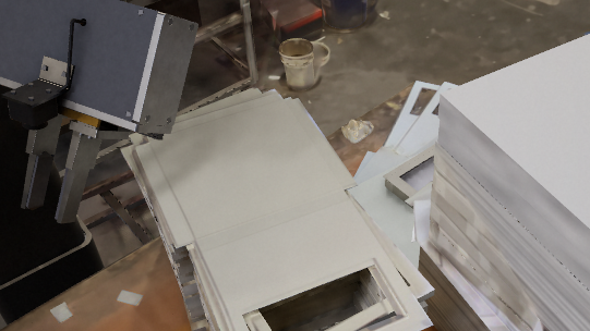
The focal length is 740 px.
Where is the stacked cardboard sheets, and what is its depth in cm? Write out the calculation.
Location: (272, 195)
Edges: (206, 275), (349, 199)
Size in pixels = sqrt((349 - 206)**2 + (275 - 199)**2) = 162 px
Real size ~ 13.2 cm
Distance = focal length * real size / size in pixels = 740 * 13.2 / 162 = 60.3 cm
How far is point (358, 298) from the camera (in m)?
0.613
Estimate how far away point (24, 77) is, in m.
0.536
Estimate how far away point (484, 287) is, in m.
0.560
